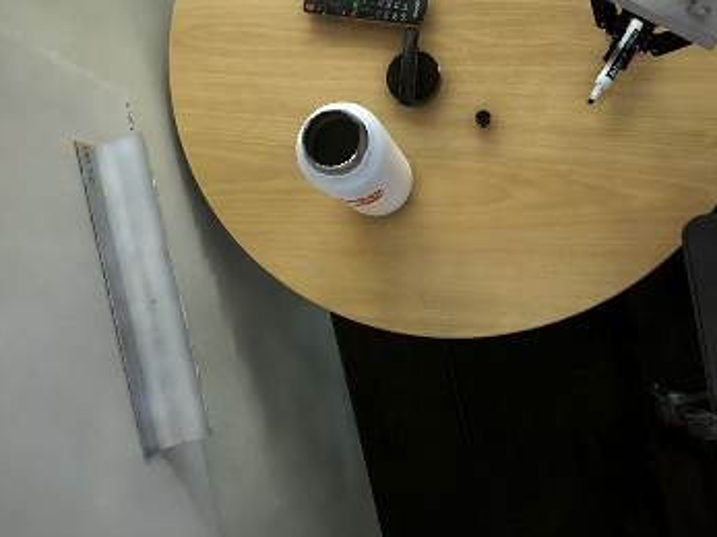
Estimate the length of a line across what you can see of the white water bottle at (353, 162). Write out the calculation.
True span ≈ 8.5 cm
Opposite edges: (324, 192), (386, 130)
Span in the image = √((386 − 324)² + (192 − 130)²) = 88 px
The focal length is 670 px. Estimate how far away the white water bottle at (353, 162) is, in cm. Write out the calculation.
Depth = focal length × true span ÷ span in the image = 670 × 8.5 ÷ 88 = 64.7 cm
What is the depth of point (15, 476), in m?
0.460
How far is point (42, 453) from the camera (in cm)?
49.0
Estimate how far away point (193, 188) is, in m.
0.938
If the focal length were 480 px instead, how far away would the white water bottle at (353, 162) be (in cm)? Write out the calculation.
Depth = focal length × true span ÷ span in the image = 480 × 8.5 ÷ 88 = 46.4 cm
